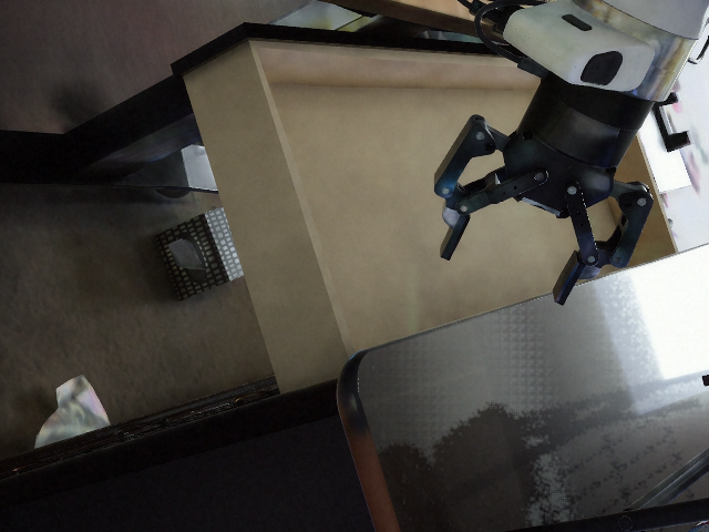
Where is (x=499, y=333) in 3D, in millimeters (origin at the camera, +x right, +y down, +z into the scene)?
(123, 57, 991)

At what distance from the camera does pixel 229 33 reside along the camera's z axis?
36.25 inches

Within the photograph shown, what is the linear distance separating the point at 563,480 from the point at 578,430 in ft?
0.212

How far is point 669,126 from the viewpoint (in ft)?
7.733

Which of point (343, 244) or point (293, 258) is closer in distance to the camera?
point (293, 258)

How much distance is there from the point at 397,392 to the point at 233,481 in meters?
0.164

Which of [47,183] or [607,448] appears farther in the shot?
[47,183]

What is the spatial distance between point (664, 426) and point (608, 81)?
56.8cm

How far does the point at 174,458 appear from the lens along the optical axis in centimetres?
95.2

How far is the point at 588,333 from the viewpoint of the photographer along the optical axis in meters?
1.128

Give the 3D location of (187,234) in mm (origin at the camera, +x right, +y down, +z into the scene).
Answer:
(-256, -48, 1791)

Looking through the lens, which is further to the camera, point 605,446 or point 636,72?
point 605,446

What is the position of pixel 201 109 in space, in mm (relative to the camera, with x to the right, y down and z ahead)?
(-126, -128, 956)

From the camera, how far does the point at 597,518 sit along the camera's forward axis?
77.6cm

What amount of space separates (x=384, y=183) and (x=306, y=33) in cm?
21.4

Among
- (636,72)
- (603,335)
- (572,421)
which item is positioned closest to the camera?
(636,72)

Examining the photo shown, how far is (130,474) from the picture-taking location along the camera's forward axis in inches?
38.76

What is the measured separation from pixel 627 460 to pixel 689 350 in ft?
0.828

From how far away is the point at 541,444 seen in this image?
0.993 meters

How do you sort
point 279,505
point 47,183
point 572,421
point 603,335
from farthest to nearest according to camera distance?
1. point 47,183
2. point 603,335
3. point 572,421
4. point 279,505

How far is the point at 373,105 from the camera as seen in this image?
46.06 inches

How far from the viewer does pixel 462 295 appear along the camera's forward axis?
1197 mm

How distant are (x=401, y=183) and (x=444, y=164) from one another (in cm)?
34.0
